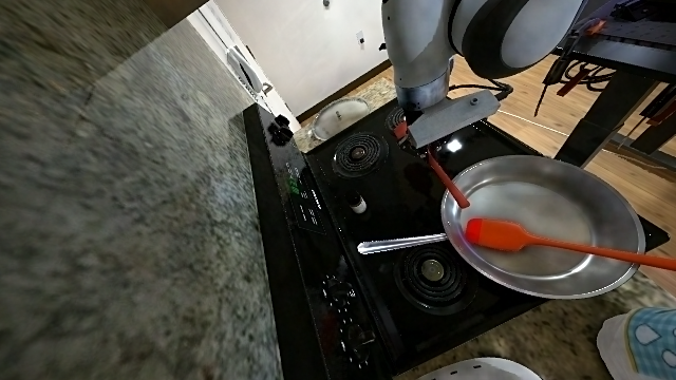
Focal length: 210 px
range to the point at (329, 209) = 68.8 centimeters
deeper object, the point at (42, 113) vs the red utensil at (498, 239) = the red utensil at (498, 239)
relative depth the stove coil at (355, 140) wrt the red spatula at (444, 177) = 33.1 centimeters
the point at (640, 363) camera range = 30.1 centimeters
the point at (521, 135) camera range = 151.2 centimeters
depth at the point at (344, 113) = 98.7 centimeters
